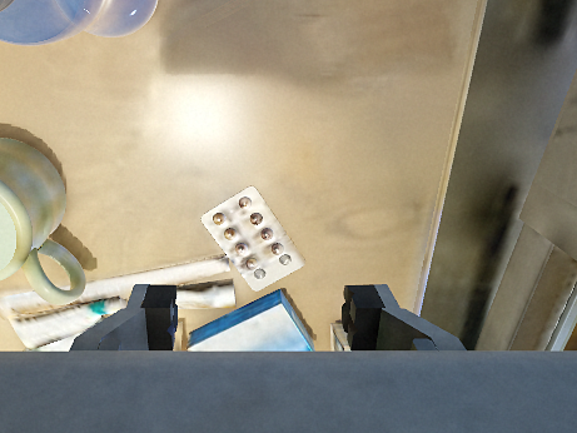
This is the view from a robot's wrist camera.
remaining gripper advance to the medicine blister pack @ 247,232?
24.9 centimetres
Does the extended centerline of the gripper come within 4 centimetres of the medicine blister pack @ 247,232? (yes/no)
no
If the hand keeps moving straight where it points, how far until the fingertips are level with the small white ointment tube @ 224,289?
24.2 centimetres
How far must the fingertips go to be at the spot at 238,237?
26.8 centimetres
My fingers vs the small white ointment tube @ 224,289: how far apart, left to right?
1.9 centimetres left
From the wrist camera view, how far is the spot at 124,290 from the fingertips?
31.9 centimetres
